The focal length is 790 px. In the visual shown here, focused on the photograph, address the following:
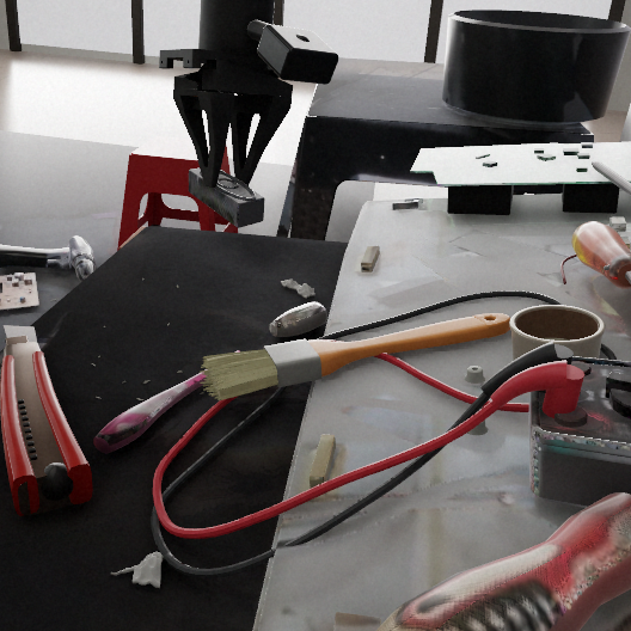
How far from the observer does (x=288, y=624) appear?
0.886ft

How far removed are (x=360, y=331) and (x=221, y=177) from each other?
0.239 m

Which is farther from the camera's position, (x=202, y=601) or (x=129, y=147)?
(x=129, y=147)

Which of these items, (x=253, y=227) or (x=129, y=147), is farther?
(x=129, y=147)

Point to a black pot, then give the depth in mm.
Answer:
(506, 79), 1377 mm

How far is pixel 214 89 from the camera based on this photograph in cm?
57.6

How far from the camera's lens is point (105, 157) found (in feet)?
7.655

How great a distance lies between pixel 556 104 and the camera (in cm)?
138.3

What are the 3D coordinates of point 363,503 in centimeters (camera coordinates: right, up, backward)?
(1.9, -7.4, -31.5)

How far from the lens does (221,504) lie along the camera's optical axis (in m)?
0.370

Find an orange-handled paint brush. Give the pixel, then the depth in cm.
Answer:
(245, 379), 40.7 cm

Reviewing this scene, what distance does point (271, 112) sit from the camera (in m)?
0.611

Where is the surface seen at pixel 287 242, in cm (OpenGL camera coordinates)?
(-2.5, 6.3, -68.2)

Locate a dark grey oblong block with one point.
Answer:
[226,195]

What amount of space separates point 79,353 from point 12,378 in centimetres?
7.5

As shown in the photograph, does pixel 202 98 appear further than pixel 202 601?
Yes

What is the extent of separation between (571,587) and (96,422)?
0.875 ft

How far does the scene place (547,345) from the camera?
0.323m

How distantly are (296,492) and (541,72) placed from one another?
3.910 feet

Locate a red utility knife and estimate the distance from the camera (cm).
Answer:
[29, 417], 38.4 cm

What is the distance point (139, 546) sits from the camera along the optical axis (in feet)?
1.119
